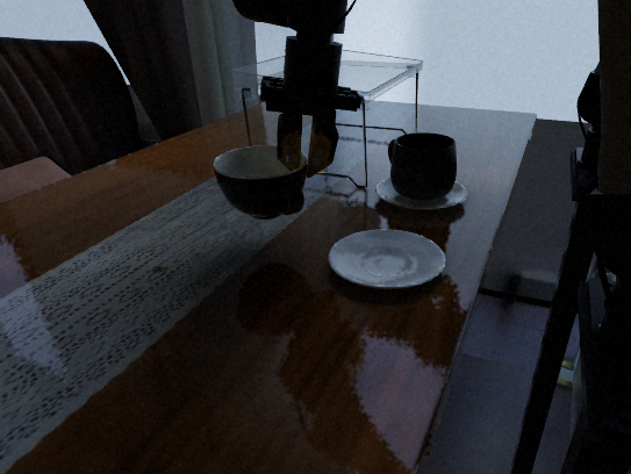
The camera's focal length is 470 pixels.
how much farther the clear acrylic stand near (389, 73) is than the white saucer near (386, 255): 268 mm
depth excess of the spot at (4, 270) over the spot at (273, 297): 79 mm
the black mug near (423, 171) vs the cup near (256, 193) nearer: The cup
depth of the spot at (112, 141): 1731 mm
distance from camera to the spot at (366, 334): 425 mm
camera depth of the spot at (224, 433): 338 mm
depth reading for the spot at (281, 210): 511 mm
